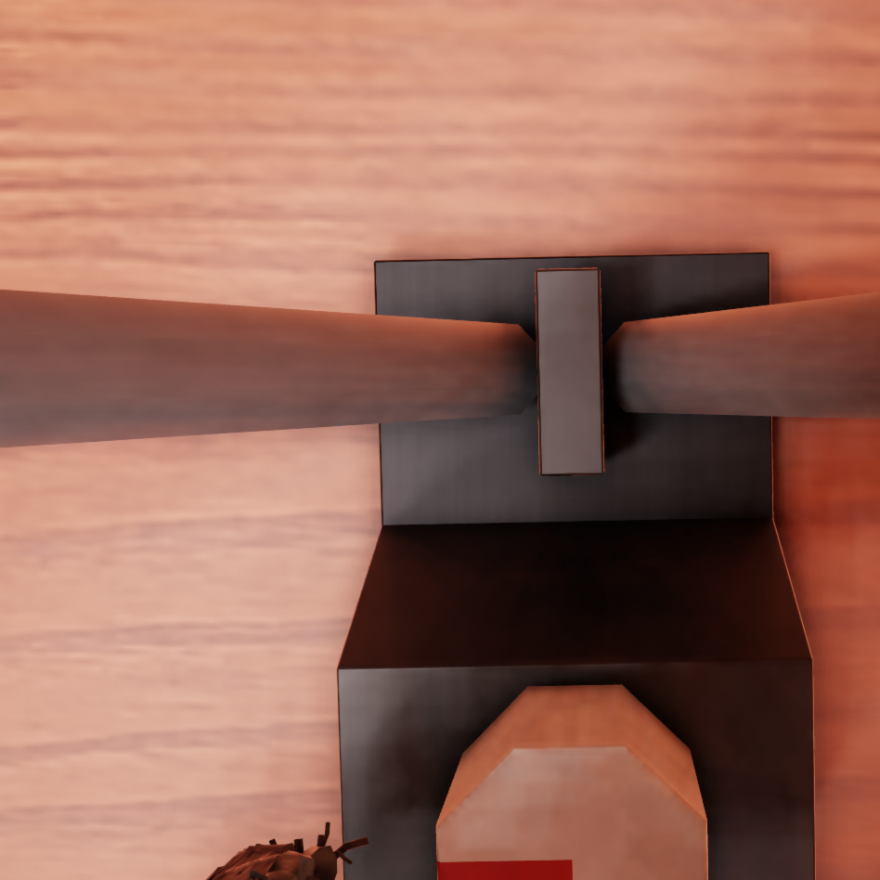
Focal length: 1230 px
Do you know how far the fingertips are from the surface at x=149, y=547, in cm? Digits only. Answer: 7.3
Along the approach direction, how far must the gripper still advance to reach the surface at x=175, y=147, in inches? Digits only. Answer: 2.7
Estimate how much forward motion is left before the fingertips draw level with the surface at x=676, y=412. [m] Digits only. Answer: 0.037
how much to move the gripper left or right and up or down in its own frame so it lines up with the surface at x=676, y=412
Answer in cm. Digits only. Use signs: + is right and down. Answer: [0.7, -2.7]
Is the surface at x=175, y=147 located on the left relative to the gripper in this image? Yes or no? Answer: yes
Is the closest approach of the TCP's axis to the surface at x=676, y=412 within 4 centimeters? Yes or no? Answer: yes
